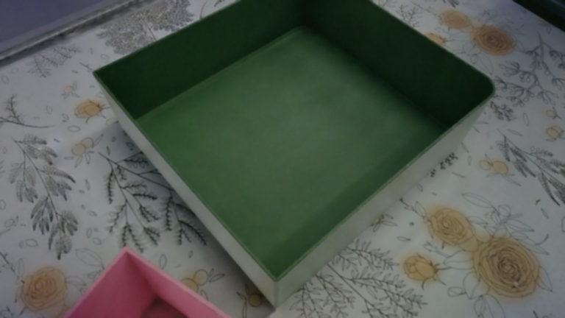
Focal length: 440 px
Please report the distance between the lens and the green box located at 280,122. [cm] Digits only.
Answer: 34
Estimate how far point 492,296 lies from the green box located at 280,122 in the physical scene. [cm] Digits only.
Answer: 19
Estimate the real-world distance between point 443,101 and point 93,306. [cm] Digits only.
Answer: 27
